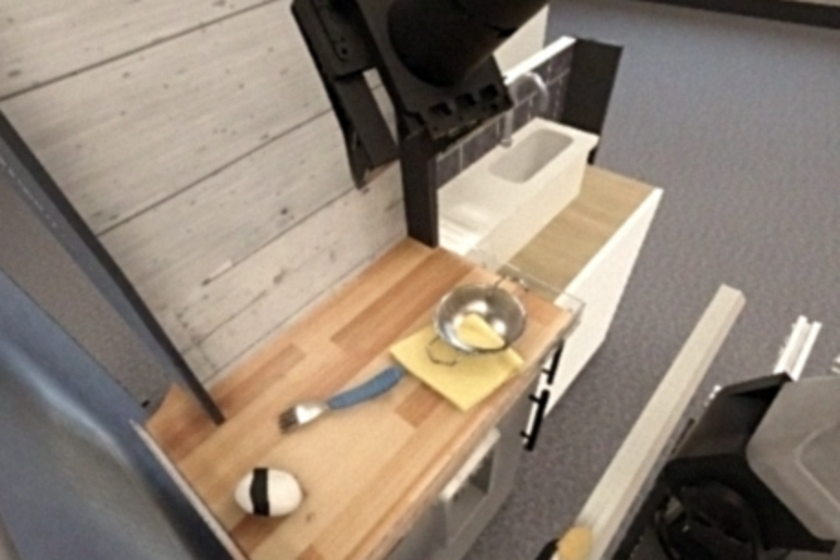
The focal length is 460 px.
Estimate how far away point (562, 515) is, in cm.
94.2
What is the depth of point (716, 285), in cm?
131.8
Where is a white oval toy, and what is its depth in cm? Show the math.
Pixel: (270, 500)
Edges: (237, 488), (302, 497)
Apparent size = √((302 − 237)² + (497 − 488)²) = 66 px
Real size ≈ 5.5 cm
Depth = focal length × real size ÷ apparent size = 460 × 5.5 ÷ 66 = 38.3 cm
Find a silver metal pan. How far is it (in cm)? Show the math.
Pixel: (479, 302)
Edges: (436, 330), (524, 309)
Apparent size = √((524 − 436)² + (330 − 309)²) = 90 px
Real size ≈ 9.6 cm
Depth = focal length × real size ÷ apparent size = 460 × 9.6 ÷ 90 = 49.1 cm
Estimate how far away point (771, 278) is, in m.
1.322
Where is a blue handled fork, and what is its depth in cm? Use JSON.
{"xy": [310, 412], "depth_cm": 44.6}
